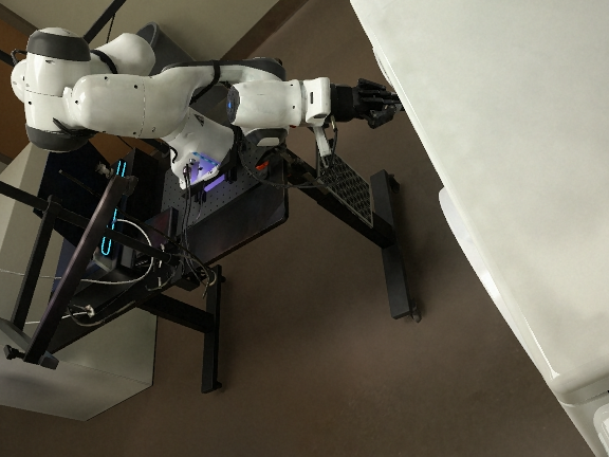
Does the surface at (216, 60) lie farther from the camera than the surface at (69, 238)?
No.
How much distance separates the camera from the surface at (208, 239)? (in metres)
About 1.43m.
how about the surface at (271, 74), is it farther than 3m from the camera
No.
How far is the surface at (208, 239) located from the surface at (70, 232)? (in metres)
About 0.39m.
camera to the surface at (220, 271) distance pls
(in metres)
About 2.52m.
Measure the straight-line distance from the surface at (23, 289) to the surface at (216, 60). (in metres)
About 0.62m.
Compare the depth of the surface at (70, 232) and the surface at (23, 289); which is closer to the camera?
The surface at (23, 289).
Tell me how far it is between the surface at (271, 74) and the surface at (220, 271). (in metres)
About 1.58m.
